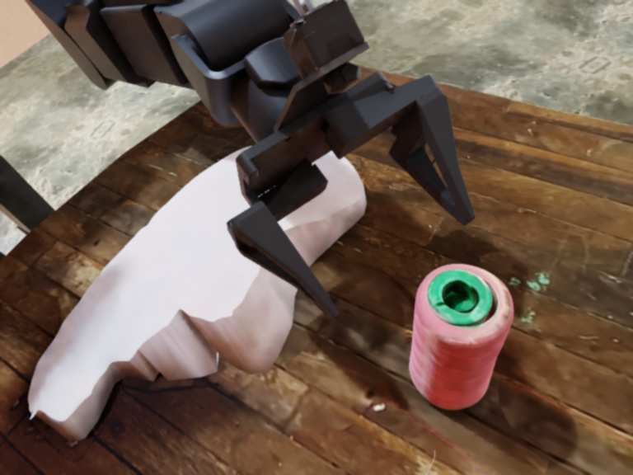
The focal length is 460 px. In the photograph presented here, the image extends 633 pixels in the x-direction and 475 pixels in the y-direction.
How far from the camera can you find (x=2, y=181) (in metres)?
0.632

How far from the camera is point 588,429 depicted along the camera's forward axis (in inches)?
11.26

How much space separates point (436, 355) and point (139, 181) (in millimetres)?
367

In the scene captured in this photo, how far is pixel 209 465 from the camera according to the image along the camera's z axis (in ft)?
1.015

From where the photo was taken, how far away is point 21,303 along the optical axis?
1.362 feet

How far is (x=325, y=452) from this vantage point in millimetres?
303

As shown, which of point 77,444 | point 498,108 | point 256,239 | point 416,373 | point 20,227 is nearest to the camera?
point 256,239

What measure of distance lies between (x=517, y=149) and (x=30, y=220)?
664 mm

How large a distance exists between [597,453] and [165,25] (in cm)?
38.9

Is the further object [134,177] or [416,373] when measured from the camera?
[134,177]

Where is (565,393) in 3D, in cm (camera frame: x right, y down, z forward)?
(16.1, 10.1, 30.0)

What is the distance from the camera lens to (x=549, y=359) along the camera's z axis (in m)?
0.314

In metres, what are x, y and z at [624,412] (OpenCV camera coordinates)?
(0.192, 0.109, 0.288)

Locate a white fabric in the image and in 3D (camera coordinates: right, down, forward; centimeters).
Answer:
(180, 256), at (-10.7, 1.5, 36.4)

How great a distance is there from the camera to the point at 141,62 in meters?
0.408

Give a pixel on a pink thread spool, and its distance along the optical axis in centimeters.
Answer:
[448,359], 23.5 centimeters

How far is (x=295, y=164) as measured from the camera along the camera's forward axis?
30.2 centimetres

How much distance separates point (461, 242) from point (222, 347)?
0.207m

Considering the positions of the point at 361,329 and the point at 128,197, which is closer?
the point at 361,329
